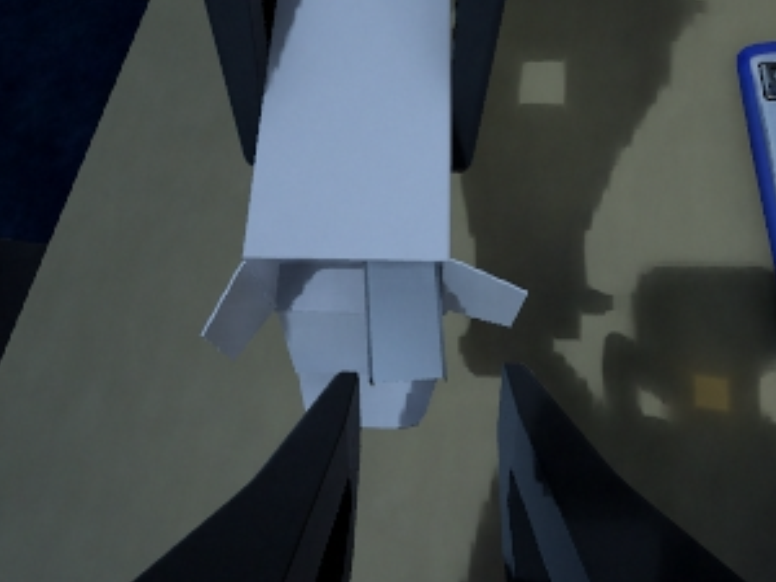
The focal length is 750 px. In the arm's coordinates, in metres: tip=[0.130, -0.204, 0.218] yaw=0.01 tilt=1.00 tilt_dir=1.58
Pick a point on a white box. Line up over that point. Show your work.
White box: at (334, 34)
Where the gripper would land: (427, 509)
Error right in the picture: about -0.016 m
Error up in the picture: about 0.059 m
Picture right, in the arm's axes = (cos(yaw), sin(yaw)) = (cos(0.01), sin(0.01)) = (1.000, 0.010)
Picture up, in the arm's axes = (-sin(yaw), cos(yaw)) = (-0.010, 1.000)
Move = error right * picture right + error up * picture up = -0.016 * (1.000, 0.010) + 0.059 * (-0.010, 1.000) = (-0.017, 0.059) m
Target = tip + move = (0.130, -0.204) + (-0.017, 0.059) = (0.113, -0.145) m
Distance to move = sqrt((-0.017)^2 + 0.059^2) = 0.061 m
Lined up already (within 0.02 m)? 0.061 >= 0.02, so no
